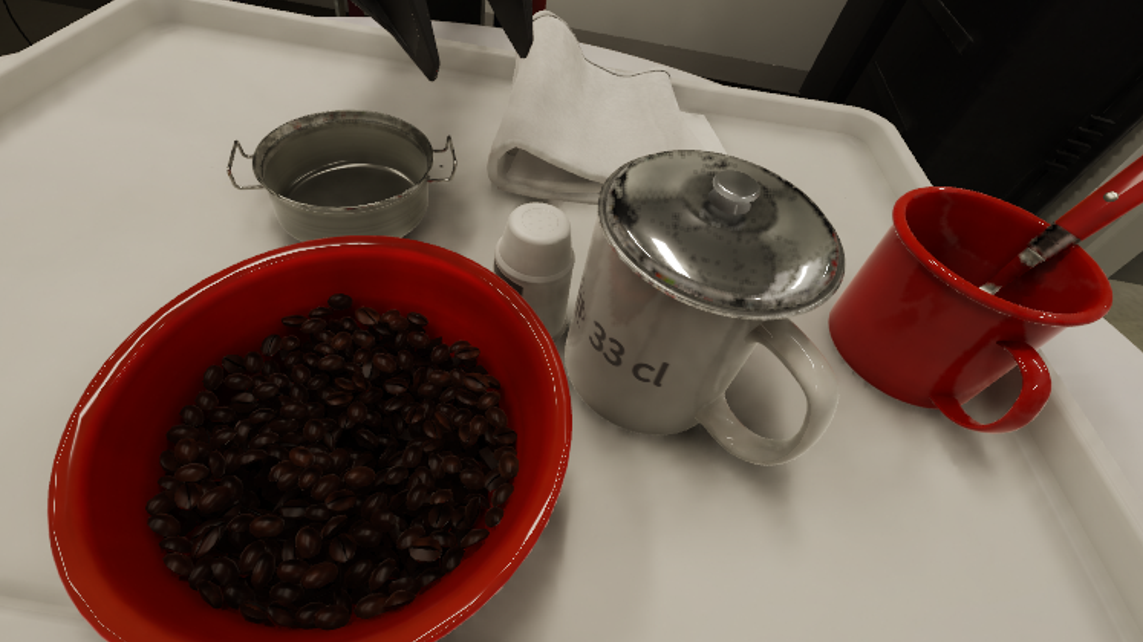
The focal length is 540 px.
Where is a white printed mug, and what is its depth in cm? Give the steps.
Position in the image: (689, 364)
Edges: (575, 301), (820, 437)
Size in the image = √((820 - 575)² + (437 - 301)²) = 280 px
Actual size ≈ 10.5 cm
Distance from the camera = focal length · actual size / size in the image = 540 · 10.5 / 280 = 20.2 cm
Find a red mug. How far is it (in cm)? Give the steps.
Position in the image: (935, 359)
Edges: (912, 404), (1028, 212)
Size in the image = √((1028 - 912)² + (404 - 212)²) = 224 px
Actual size ≈ 11.2 cm
Distance from the camera = focal length · actual size / size in the image = 540 · 11.2 / 224 = 27.0 cm
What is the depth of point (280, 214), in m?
0.299
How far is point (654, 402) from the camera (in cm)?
23.0
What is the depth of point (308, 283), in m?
0.235
